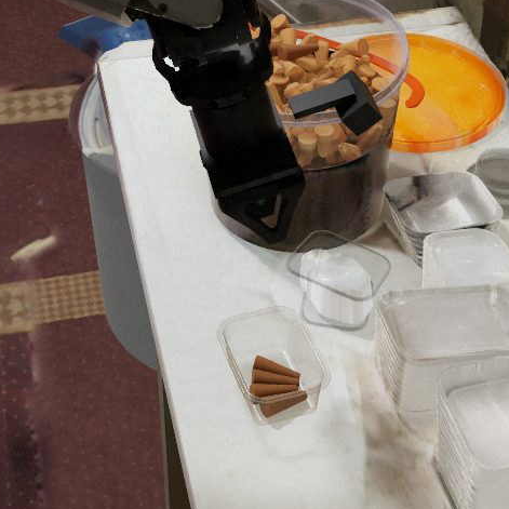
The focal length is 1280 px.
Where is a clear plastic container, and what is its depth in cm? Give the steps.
Pixel: (366, 267)
Edges: (298, 246), (381, 284)
Apparent span = sqrt((381 - 298)**2 + (284 - 246)**2) = 91 px
Physical span ~ 8.5 cm
Depth = focal length * physical span / apparent span = 1280 * 8.5 / 91 = 119.6 cm
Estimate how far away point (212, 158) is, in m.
0.962
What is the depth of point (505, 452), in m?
0.935
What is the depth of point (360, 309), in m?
1.126
